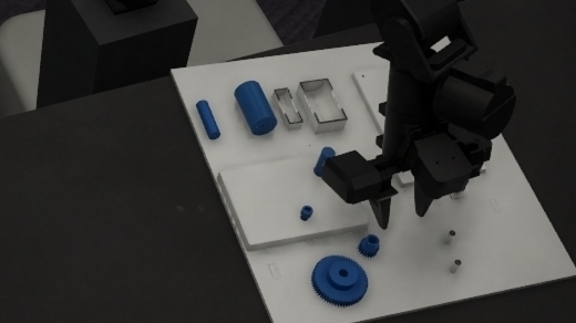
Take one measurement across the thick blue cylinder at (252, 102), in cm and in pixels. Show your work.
Actual size ≈ 6.6 cm
Edges: (242, 83), (268, 133)
Size in pixels = √((268 - 242)² + (133 - 83)²) = 56 px
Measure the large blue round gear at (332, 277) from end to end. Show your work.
Actual size ≈ 6.2 cm
Edges: (313, 269), (365, 291)
Size in pixels = √((365 - 313)² + (291 - 269)²) = 56 px
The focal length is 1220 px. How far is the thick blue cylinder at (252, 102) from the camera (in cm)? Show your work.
Depth = focal length × actual size / size in pixels = 1220 × 6.6 / 56 = 143.8 cm
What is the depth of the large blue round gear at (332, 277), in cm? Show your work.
Depth = focal length × actual size / size in pixels = 1220 × 6.2 / 56 = 135.1 cm
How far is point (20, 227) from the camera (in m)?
1.31
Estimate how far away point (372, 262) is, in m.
1.37
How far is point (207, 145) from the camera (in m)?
1.42
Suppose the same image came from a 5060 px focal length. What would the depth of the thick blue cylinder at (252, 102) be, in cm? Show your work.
Depth = focal length × actual size / size in pixels = 5060 × 6.6 / 56 = 596.4 cm
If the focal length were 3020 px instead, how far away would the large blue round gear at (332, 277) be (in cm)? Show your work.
Depth = focal length × actual size / size in pixels = 3020 × 6.2 / 56 = 334.4 cm
